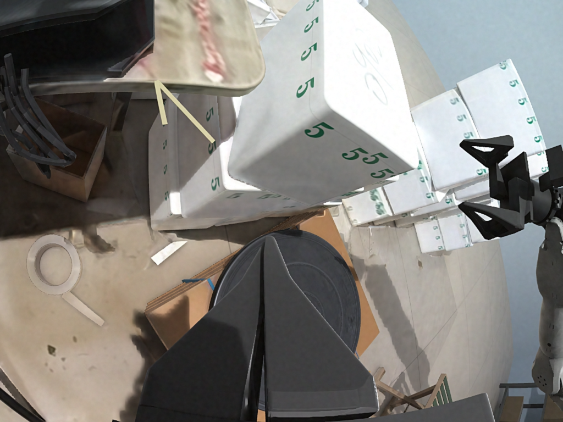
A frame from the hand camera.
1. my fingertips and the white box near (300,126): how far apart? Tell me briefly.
About 148 mm straight-line.
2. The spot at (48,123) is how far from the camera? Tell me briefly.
140 mm or so.
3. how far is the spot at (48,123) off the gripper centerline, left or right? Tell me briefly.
About 153 mm left.
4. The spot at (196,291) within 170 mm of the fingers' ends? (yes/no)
no
